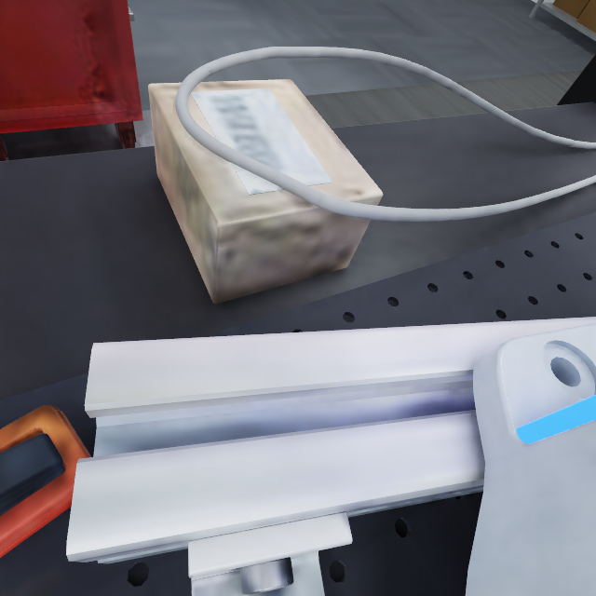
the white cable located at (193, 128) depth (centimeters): 15.3
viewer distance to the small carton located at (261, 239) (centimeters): 14.9
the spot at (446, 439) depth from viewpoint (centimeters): 9.7
